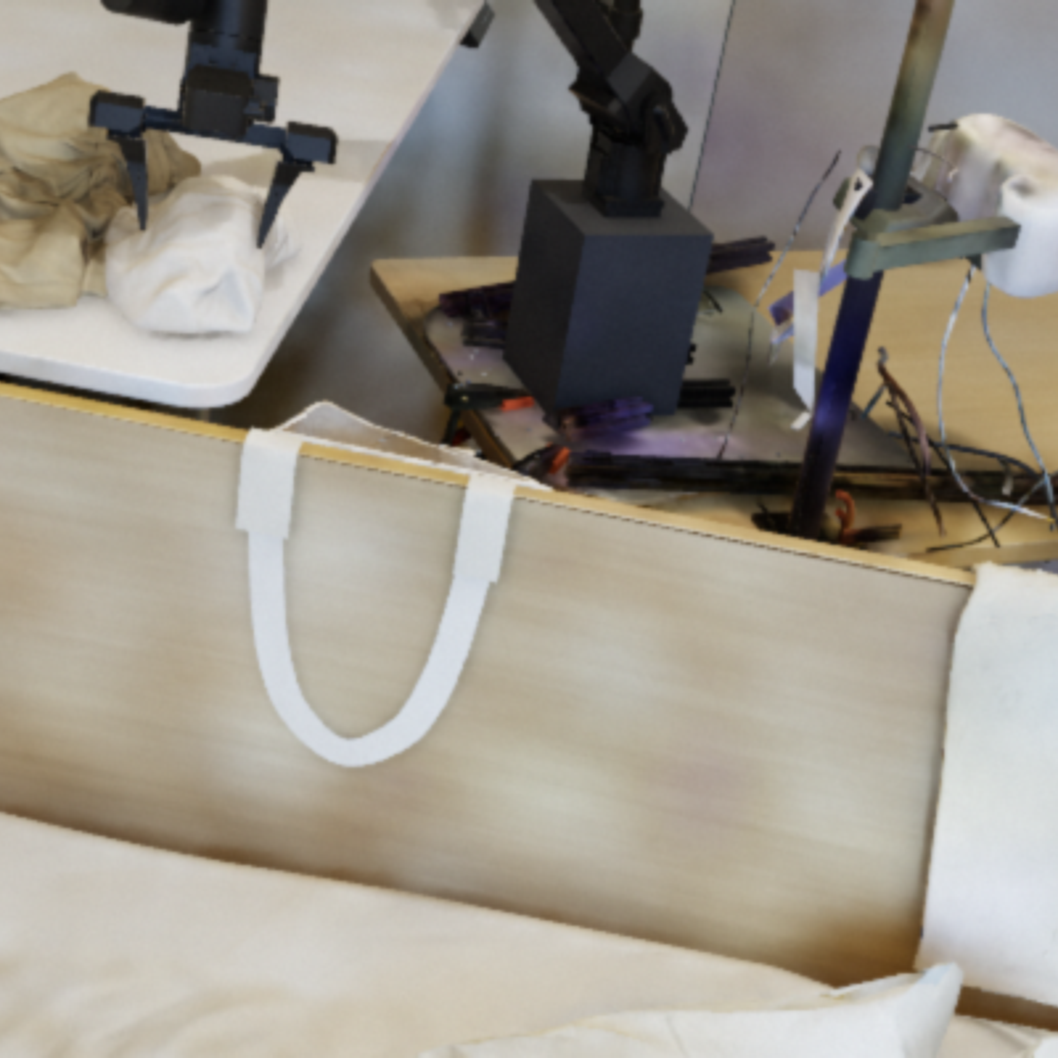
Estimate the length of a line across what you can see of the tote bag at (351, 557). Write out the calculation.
Physical span ≈ 23.8 cm
Edges: (277, 713), (410, 436)
Span in the image = √((410 − 277)² + (713 − 436)²) = 307 px
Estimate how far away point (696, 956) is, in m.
1.41
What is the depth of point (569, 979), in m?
1.36
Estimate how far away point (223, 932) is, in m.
1.34
